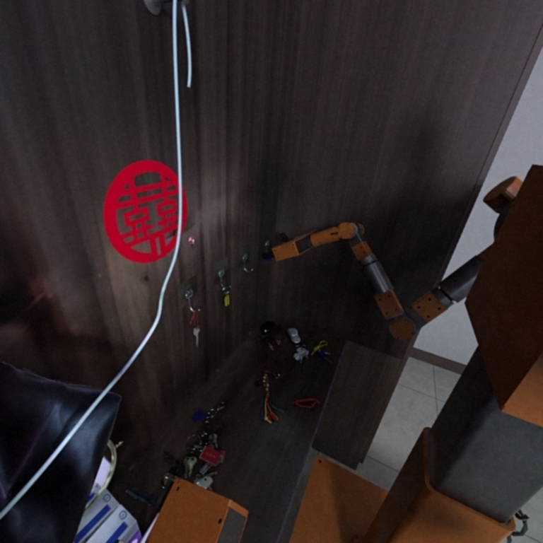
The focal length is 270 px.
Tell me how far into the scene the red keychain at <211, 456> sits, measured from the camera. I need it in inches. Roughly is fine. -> ~25 inches.
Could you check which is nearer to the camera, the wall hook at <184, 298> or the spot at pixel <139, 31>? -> The spot at pixel <139, 31>.
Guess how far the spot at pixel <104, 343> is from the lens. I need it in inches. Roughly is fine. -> ~18 inches.
